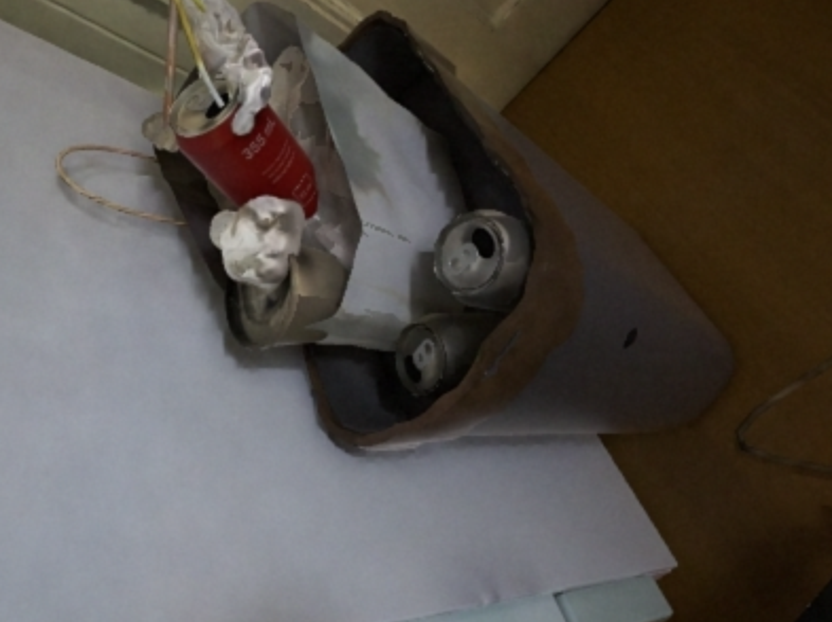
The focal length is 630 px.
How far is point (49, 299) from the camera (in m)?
0.399
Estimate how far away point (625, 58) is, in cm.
103.5
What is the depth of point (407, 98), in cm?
65.5
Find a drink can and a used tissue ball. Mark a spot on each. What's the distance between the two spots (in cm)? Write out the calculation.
Drink can: at (502, 261), depth ≈ 39.5 cm
Used tissue ball: at (244, 246), depth ≈ 40.0 cm
Offset across the image ≈ 16.2 cm
Depth offset = 40.0 - 39.5 = 0.5 cm
Total distance = sqrt(offset across the image^2 + depth offset^2) = sqrt(16.2^2 + 0.5^2) = 16.2 cm
